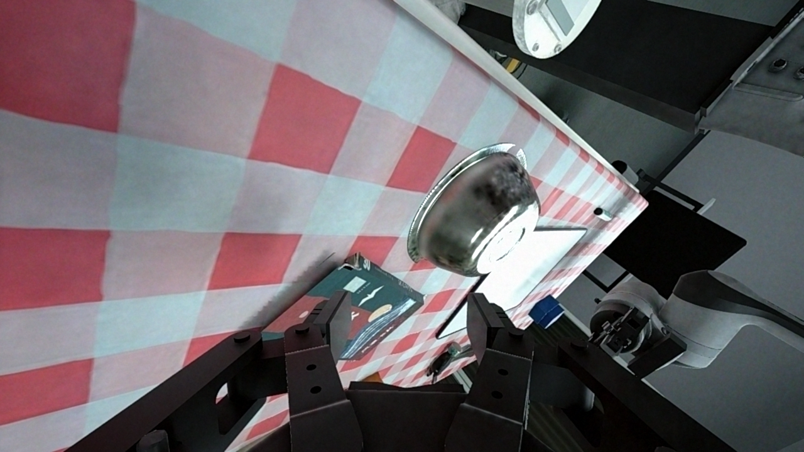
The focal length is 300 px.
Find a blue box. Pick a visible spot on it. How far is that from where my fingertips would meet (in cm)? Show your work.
Where the fingertips would meet: pixel (408, 311), depth ≈ 14.8 cm
Blue box: pixel (541, 313), depth ≈ 83.7 cm
Ahead = object depth - fingertip depth = 83.7 - 14.8 = 68.9 cm
Right of the fingertips ≈ 38.5 cm
Down from the fingertips ≈ 20.2 cm
Distance = √(ahead² + right² + down²) = √(68.9² + 38.5² + 20.2²) = 81.5 cm
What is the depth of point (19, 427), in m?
0.151
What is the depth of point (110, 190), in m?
0.108
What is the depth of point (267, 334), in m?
0.198
